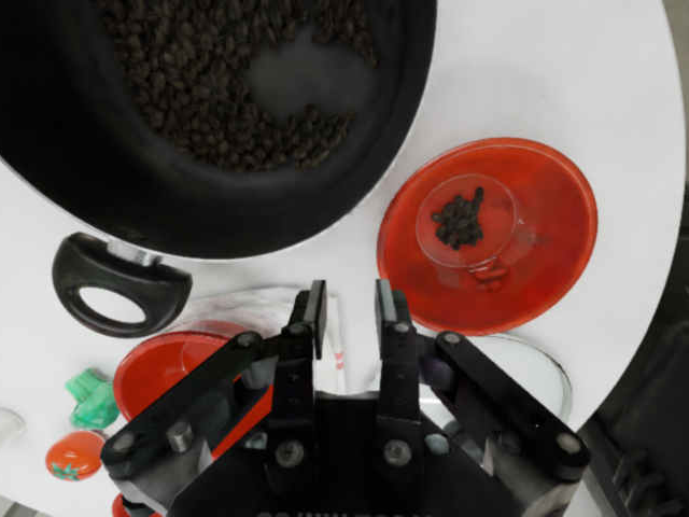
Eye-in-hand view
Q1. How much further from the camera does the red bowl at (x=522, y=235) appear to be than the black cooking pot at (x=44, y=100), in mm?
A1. 79

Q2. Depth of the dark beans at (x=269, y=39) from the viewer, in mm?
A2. 252

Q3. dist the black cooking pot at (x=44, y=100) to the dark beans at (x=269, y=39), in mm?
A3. 147

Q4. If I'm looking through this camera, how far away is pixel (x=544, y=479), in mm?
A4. 94

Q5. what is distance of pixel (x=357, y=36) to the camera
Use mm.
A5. 250

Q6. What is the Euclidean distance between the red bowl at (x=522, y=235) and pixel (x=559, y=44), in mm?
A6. 145

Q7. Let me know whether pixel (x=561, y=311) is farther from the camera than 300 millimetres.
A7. yes

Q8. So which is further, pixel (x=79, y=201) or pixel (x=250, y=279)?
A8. pixel (x=250, y=279)

